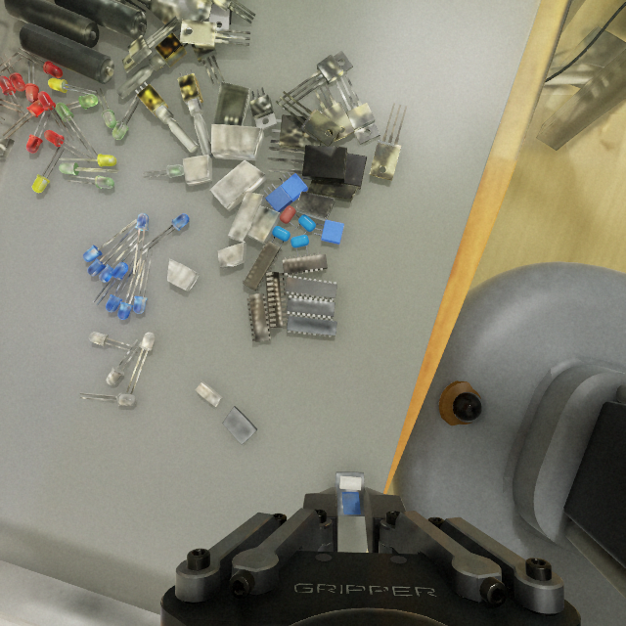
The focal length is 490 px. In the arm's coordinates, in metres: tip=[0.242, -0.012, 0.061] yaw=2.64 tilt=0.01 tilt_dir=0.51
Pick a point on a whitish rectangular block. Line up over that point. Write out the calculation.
Whitish rectangular block: pixel (240, 220)
Where the gripper would land: (348, 478)
Error right in the picture ~ -0.055 m
Error up in the picture ~ 0.127 m
Picture right, in the arm's axes = (cos(yaw), sin(yaw)) = (cos(2.64), sin(2.64)) = (-0.877, 0.481)
Picture up, in the arm's axes = (-sin(yaw), cos(yaw)) = (-0.481, -0.877)
Move = error right * picture right + error up * picture up = -0.055 * (-0.877, 0.481) + 0.127 * (-0.481, -0.877) = (-0.013, -0.138) m
Target = tip + move = (0.242, -0.012) + (-0.013, -0.138) = (0.229, -0.150) m
Distance to move = sqrt((-0.013)**2 + (-0.138)**2) = 0.139 m
Lined up before moving (within 0.02 m)? 0.139 >= 0.02, so no
